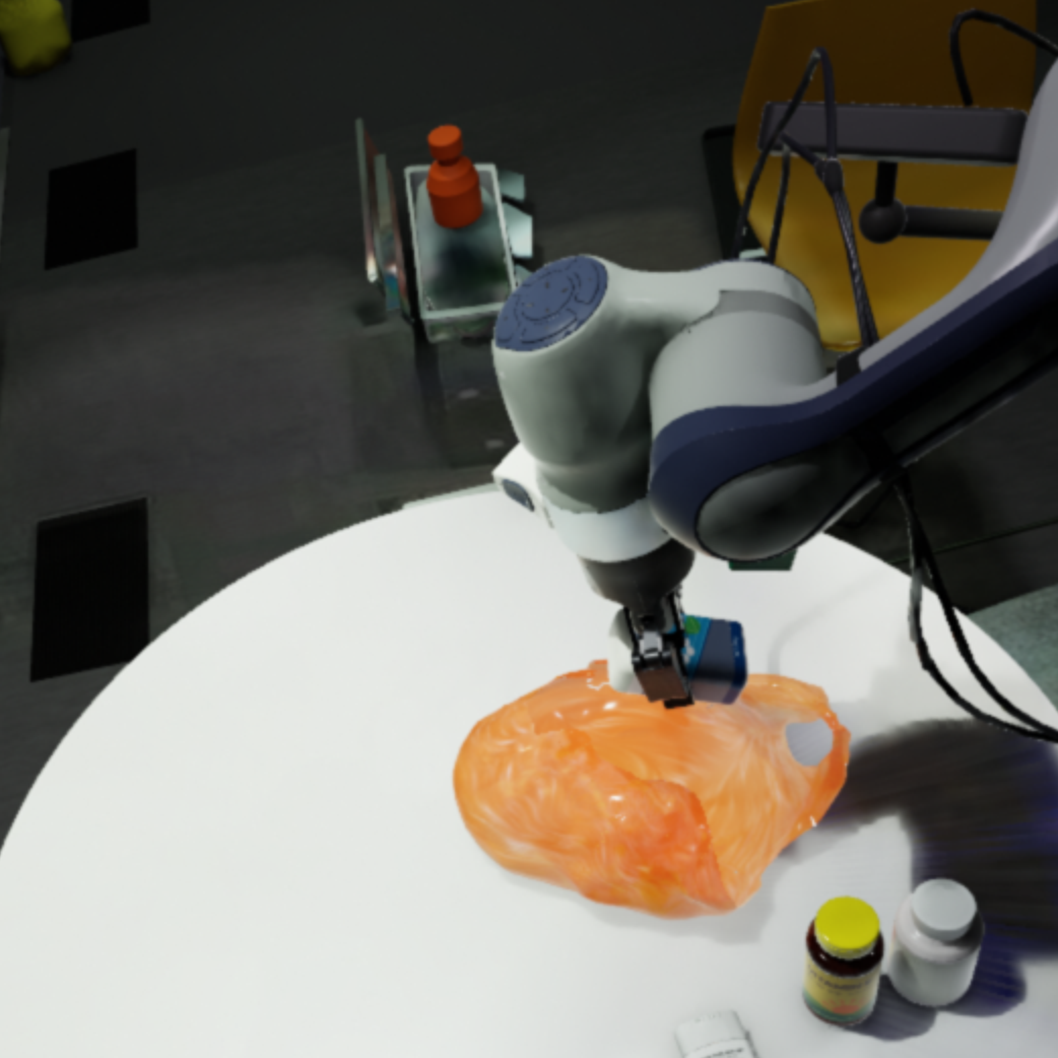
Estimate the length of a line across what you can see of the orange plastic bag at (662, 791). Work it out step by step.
Actual size ≈ 28.8 cm
Opposite edges: (452, 771), (828, 807)
Size in the image = √((828 − 452)² + (807 − 771)²) = 378 px
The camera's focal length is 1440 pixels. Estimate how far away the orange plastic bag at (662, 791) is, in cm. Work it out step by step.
Distance from the camera = focal length × actual size ÷ size in the image = 1440 × 28.8 ÷ 378 = 109.7 cm
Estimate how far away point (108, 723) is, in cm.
132.7
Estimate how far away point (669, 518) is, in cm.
76.6
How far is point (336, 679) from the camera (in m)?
1.304
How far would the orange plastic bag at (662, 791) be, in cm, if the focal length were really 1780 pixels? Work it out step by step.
Distance from the camera = focal length × actual size ÷ size in the image = 1780 × 28.8 ÷ 378 = 135.6 cm
